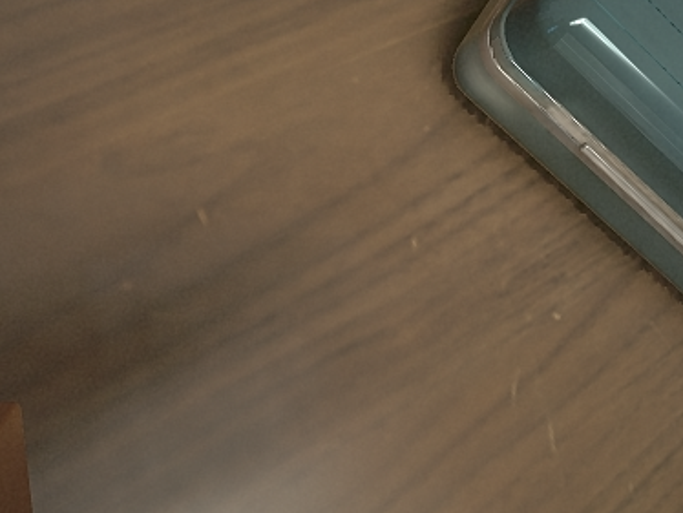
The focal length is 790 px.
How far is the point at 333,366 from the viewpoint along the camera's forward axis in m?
0.178

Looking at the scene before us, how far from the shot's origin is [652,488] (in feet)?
0.697

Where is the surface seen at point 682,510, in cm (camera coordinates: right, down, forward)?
(9.0, 6.7, 21.5)

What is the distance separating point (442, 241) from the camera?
0.641ft

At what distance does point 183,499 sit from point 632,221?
0.128 meters

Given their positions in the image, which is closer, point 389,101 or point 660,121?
point 660,121

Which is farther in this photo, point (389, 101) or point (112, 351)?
point (389, 101)

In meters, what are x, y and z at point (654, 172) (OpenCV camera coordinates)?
(0.072, -0.019, 0.183)

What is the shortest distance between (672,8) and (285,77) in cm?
8.7

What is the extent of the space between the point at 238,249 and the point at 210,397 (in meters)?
0.032

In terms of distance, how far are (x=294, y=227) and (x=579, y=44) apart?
73 mm

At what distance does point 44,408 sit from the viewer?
15.1cm

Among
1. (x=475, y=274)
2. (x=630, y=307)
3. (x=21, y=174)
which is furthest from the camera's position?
(x=630, y=307)

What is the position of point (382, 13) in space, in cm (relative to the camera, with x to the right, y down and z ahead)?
(1.0, -6.1, 19.7)

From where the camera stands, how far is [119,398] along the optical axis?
0.516 ft

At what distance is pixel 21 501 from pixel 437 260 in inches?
5.39

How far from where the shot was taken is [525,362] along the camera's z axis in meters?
0.201

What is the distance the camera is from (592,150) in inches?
7.30

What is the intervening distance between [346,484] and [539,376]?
0.059 metres

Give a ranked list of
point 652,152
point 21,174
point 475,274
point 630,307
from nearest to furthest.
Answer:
point 21,174
point 652,152
point 475,274
point 630,307

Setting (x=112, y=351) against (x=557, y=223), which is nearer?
(x=112, y=351)

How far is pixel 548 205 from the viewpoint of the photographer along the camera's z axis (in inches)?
8.31

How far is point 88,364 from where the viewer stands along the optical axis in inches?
6.13
